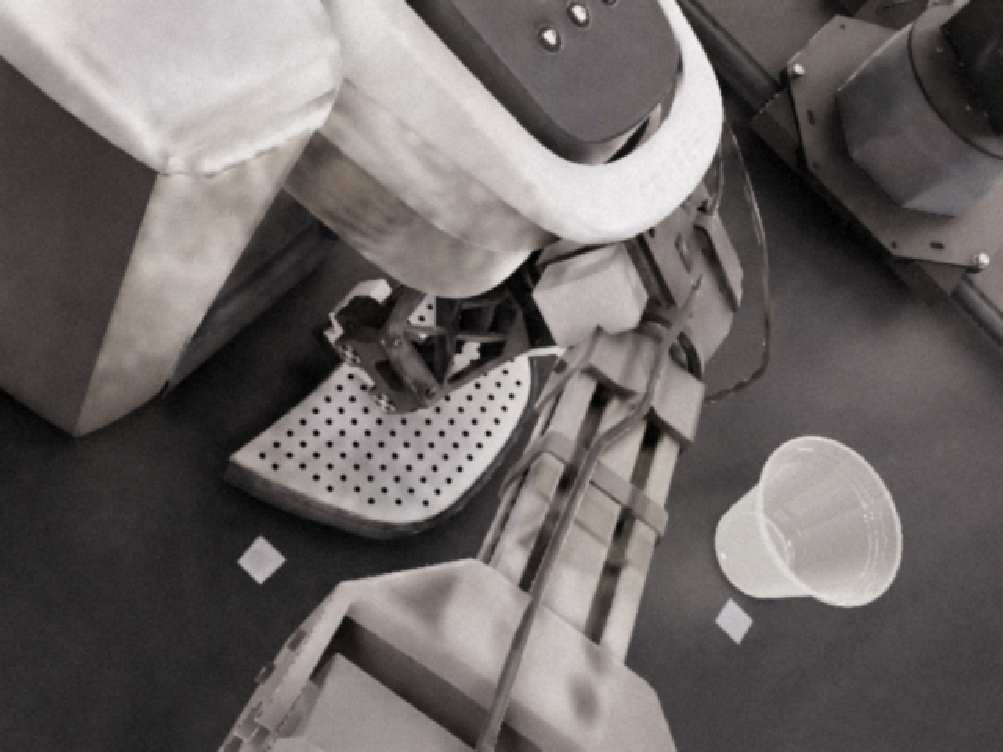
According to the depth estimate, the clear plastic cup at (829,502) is 67 cm from the camera.
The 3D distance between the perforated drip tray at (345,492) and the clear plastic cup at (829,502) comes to 29 cm.
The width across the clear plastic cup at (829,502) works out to 10 cm.
